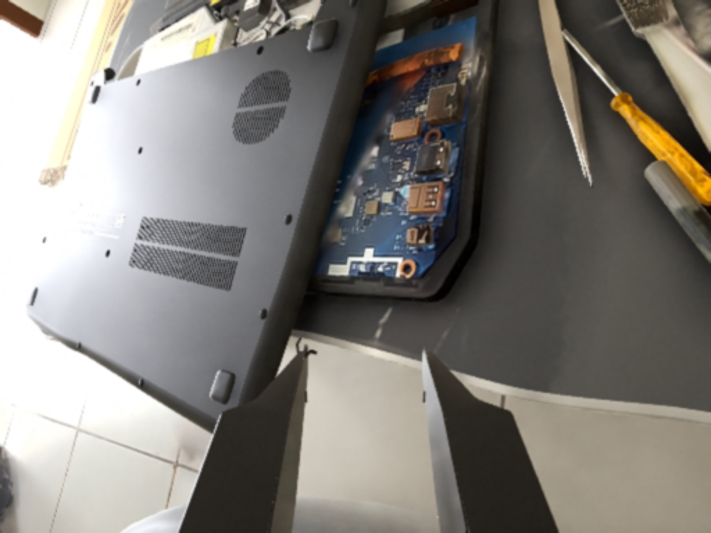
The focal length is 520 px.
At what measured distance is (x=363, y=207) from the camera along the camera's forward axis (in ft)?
0.840

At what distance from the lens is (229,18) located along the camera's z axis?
40.3 centimetres

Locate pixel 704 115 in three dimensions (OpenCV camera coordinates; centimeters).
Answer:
(11.6, -5.0, 17.4)

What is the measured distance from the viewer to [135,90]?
0.427 meters

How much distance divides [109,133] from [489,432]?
1.456 feet

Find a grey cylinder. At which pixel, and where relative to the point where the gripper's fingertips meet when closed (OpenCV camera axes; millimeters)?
(658,178), offset (100, -52, 46)

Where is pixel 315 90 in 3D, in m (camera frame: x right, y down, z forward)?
(-0.021, -0.093, 0.275)

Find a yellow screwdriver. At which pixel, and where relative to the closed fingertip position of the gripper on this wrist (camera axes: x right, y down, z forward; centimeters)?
(656, 136), offset (10.2, -6.8, 5.2)

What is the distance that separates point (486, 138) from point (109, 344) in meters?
0.277

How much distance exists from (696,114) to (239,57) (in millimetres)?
260

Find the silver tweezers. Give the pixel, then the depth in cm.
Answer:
(558, 40), 21.6 cm

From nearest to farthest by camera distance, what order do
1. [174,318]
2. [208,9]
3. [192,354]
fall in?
[192,354]
[174,318]
[208,9]

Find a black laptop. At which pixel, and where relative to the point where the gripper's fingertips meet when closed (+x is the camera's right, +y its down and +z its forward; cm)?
(174,214), offset (-11.9, -5.6, 21.0)

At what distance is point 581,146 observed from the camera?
0.660ft

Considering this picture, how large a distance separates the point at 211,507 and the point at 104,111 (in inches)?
18.36

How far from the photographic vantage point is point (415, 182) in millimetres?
240

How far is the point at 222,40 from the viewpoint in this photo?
383 millimetres

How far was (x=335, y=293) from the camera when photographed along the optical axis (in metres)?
0.255

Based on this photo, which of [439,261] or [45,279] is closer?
[439,261]

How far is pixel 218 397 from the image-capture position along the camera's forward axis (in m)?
0.263

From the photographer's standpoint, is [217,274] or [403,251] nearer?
[403,251]
